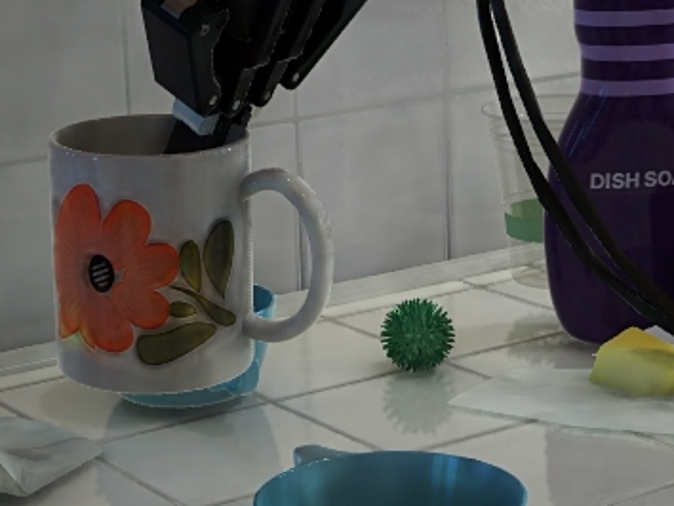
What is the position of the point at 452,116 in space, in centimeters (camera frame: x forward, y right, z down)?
(132.5, 7.2, -8.5)

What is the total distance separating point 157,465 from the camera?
3.356ft

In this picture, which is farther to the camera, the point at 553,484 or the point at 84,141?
the point at 553,484

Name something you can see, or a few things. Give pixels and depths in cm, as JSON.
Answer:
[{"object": "crumpled cloth", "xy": [40, 447], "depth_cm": 103.8}, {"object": "green spiky ball", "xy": [421, 328], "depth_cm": 114.4}, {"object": "white mug", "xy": [118, 189], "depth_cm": 84.0}]

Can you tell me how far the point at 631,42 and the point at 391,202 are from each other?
0.22 meters

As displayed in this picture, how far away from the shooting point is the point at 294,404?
3.632ft

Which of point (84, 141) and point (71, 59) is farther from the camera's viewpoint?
point (71, 59)

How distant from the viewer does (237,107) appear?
88.1cm

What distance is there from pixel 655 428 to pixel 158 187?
1.061 feet

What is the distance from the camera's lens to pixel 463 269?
134.9 centimetres

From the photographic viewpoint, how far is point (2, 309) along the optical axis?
117.4 cm

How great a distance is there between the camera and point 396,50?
129.2 cm

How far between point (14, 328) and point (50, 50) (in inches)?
6.11

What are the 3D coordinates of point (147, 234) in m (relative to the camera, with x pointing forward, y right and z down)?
(0.844, -0.075, -0.007)

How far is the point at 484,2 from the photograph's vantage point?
719mm

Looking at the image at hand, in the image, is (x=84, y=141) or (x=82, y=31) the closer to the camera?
(x=84, y=141)

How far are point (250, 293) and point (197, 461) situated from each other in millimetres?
166

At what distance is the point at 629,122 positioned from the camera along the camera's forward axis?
115.2cm
